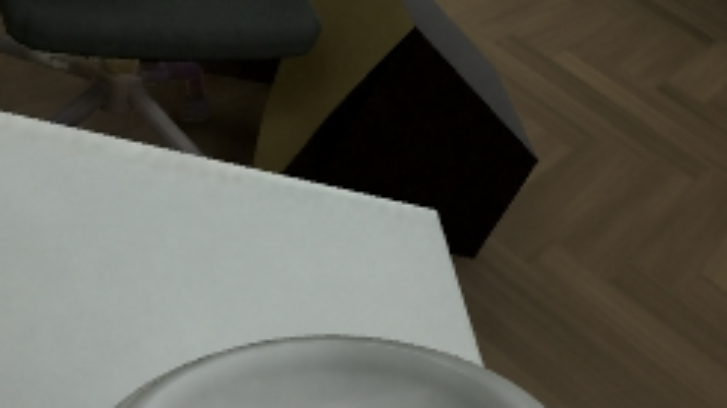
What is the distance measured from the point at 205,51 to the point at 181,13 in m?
0.061

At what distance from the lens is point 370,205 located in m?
0.515

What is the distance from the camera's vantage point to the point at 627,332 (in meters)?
1.812

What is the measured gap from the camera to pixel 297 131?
1516 mm

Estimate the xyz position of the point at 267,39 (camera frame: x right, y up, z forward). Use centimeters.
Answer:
(-14.1, 23.9, 126.3)

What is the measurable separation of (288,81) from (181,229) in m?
1.117

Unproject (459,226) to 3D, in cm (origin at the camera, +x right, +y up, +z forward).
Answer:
(18.5, -4.3, 171.4)

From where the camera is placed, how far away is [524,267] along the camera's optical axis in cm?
184.0

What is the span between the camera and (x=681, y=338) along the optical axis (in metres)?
1.871

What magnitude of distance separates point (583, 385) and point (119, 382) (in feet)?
4.584

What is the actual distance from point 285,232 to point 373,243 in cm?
5.3

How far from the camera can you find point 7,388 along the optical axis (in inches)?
13.00

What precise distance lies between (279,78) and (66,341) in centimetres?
121.0

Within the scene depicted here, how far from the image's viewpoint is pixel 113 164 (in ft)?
1.487

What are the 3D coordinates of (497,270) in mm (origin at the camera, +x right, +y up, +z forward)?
(271, -135, 1795)

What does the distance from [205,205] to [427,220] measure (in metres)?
0.139

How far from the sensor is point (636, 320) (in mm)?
1856

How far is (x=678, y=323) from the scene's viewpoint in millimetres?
1908
